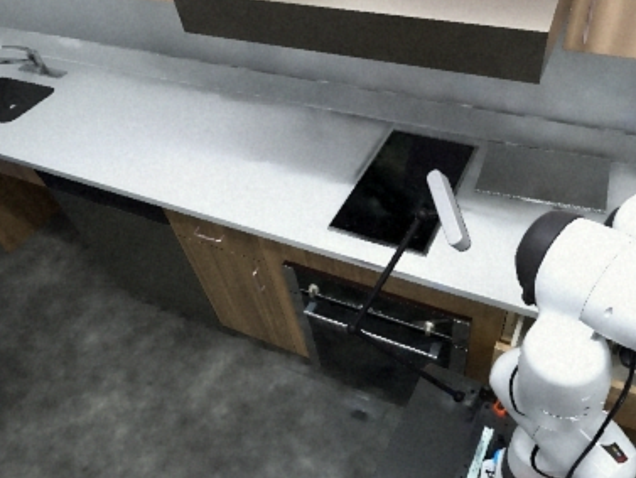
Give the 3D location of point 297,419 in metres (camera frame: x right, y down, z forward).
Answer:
(-0.077, 0.708, 2.024)

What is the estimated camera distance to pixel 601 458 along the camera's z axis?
0.693 metres

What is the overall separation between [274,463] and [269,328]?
499mm

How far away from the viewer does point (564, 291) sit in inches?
21.73

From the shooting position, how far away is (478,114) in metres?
1.614

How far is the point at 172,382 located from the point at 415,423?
1.344m

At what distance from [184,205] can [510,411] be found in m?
1.173

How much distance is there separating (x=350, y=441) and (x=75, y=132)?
61.10 inches

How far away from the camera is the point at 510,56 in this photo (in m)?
0.843

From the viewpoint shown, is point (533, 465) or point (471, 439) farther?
point (471, 439)

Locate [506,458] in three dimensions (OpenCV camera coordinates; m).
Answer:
(0.355, 0.412, 0.938)

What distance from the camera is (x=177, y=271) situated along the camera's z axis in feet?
6.752

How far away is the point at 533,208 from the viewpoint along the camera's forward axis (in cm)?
142.0

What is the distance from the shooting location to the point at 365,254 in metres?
1.398

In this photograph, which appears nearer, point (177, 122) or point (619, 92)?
point (619, 92)

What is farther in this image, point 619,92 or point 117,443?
point 117,443

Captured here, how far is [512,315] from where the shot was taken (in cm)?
131.4
